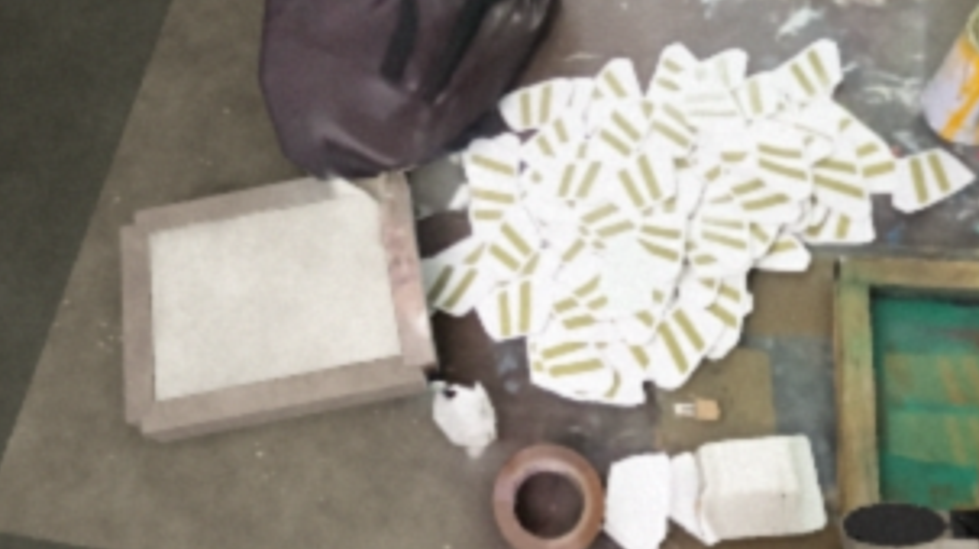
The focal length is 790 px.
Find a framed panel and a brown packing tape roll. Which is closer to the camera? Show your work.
Framed panel: at (340, 289), depth ≈ 93.6 cm
Brown packing tape roll: at (576, 466), depth ≈ 84.2 cm
Depths: 84.2 < 93.6
Answer: brown packing tape roll
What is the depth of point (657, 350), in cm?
91.3
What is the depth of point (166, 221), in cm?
97.9
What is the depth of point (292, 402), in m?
0.890
